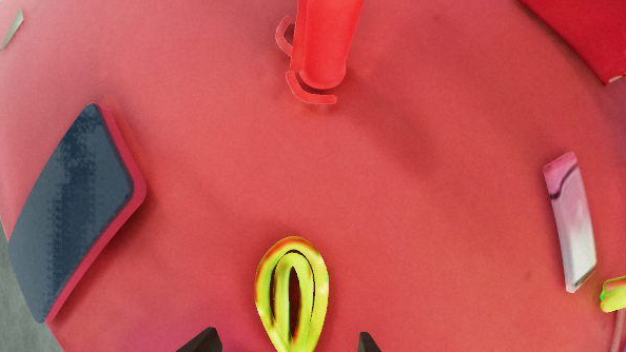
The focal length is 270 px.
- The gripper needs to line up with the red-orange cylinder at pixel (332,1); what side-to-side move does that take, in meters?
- Right 0.018 m.
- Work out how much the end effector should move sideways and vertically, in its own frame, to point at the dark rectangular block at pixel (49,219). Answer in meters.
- Left 0.159 m, up 0.037 m.
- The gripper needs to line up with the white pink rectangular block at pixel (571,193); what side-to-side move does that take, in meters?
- Right 0.162 m.
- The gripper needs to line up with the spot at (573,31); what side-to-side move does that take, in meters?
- Right 0.203 m.
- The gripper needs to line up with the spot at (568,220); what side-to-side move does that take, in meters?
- Right 0.158 m.
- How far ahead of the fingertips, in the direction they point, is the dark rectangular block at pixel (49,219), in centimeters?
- Roughly 2.5 cm.
